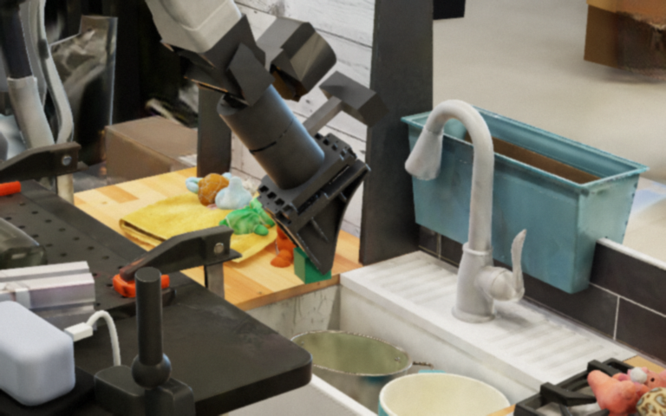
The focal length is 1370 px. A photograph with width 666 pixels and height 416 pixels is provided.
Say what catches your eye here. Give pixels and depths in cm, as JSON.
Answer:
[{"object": "gray faucet spout", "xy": [429, 151], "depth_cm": 141.4}, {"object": "green cube block", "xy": [300, 259], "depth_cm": 137.9}, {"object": "gray faucet lever", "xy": [504, 280], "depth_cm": 135.4}]

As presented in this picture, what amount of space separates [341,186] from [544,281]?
0.23 meters

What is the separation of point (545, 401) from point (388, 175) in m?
0.39

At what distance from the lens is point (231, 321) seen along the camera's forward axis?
1041 millimetres

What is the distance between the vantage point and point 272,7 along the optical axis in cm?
165.9

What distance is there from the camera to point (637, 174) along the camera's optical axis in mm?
1342

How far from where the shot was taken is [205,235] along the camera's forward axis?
1.08 metres

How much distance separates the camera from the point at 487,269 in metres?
1.38

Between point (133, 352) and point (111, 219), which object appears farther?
point (111, 219)

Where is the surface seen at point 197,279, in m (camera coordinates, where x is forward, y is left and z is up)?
(1.485, 0.148, -0.078)

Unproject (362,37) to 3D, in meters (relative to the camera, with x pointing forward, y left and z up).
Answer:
(1.532, -0.033, 0.191)

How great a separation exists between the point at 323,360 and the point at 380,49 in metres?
0.34

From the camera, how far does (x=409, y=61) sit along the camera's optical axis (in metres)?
1.48

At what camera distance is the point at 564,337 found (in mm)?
1369

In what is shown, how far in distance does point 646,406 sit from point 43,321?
50.6 centimetres

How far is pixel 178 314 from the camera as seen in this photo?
1051mm

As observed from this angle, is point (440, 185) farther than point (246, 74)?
Yes

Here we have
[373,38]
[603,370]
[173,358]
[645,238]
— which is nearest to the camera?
[173,358]
